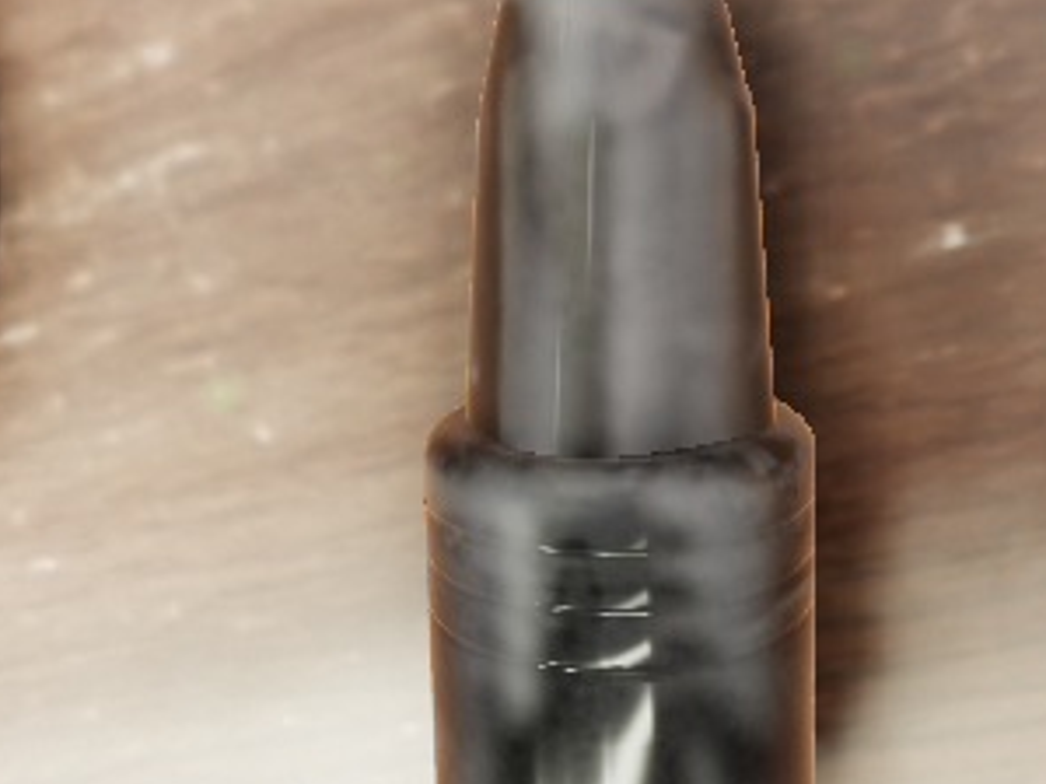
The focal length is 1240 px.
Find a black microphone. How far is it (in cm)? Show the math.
Position in the image: (627, 680)
Edges: (423, 456), (814, 456)
Size in pixels = 814 - 423 = 391 px
True size ≈ 3.0 cm
Distance = focal length * true size / size in pixels = 1240 * 3.0 / 391 = 9.5 cm
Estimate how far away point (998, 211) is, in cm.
10.9
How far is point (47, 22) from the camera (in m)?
0.119
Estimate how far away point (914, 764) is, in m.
0.122
